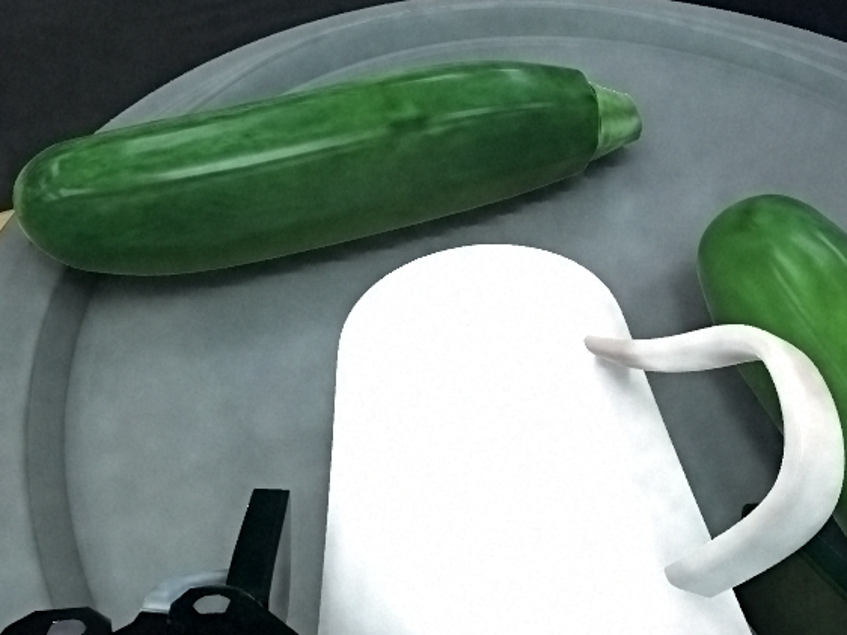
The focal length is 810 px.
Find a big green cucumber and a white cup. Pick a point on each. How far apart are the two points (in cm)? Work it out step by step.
Big green cucumber: pixel (98, 216), depth ≈ 20.8 cm
White cup: pixel (516, 515), depth ≈ 11.6 cm
Gap across the image ≈ 10.4 cm
Depth gap = 20.8 − 11.6 = 9.2 cm
Straight-line distance = √(gap across the image² + depth gap²) = √(10.4² + 9.2²) = 13.9 cm
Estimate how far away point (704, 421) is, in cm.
20.6
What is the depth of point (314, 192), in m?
0.22
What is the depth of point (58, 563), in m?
0.18
